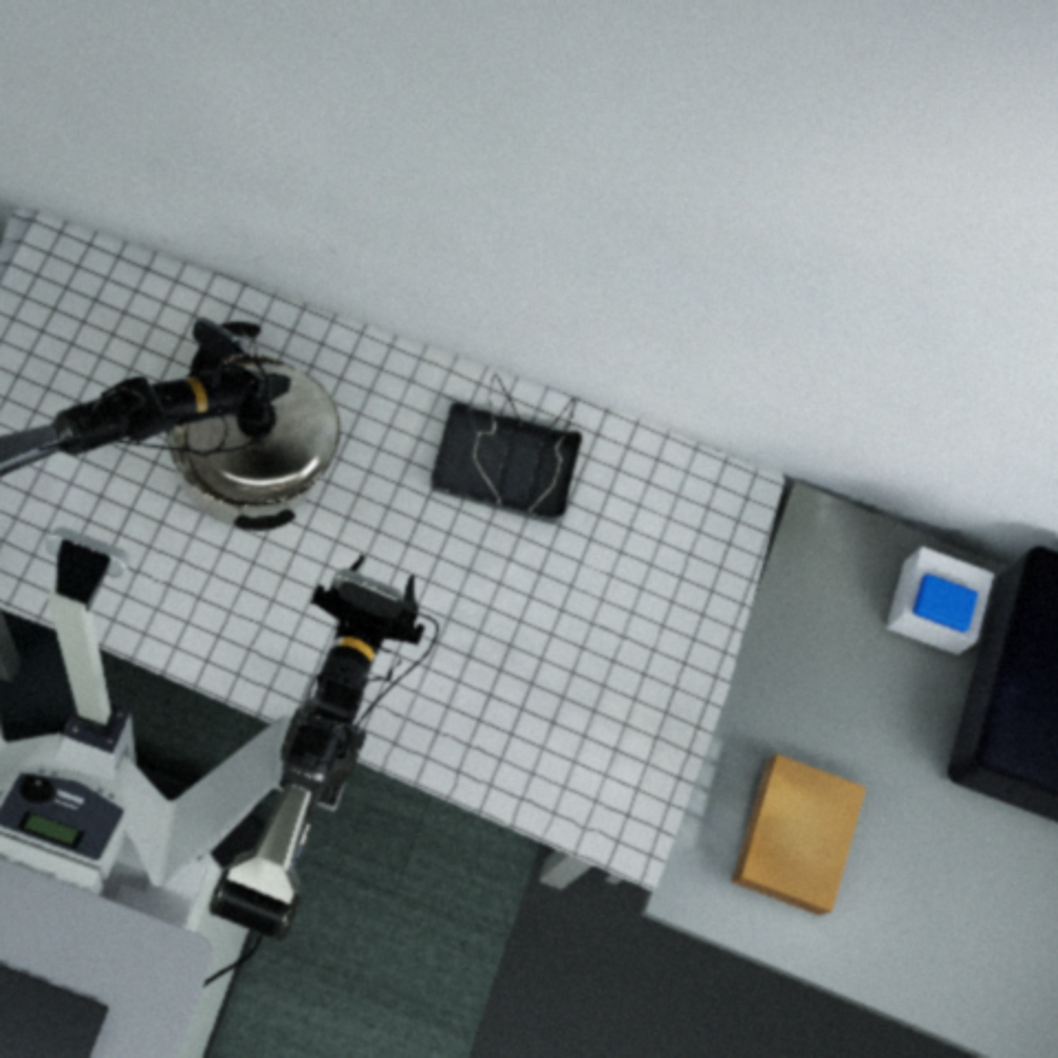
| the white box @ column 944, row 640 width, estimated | 0.13 m |
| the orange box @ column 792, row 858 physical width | 0.14 m |
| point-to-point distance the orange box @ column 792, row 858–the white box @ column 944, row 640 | 0.40 m |
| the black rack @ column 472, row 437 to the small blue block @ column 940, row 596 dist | 0.70 m |
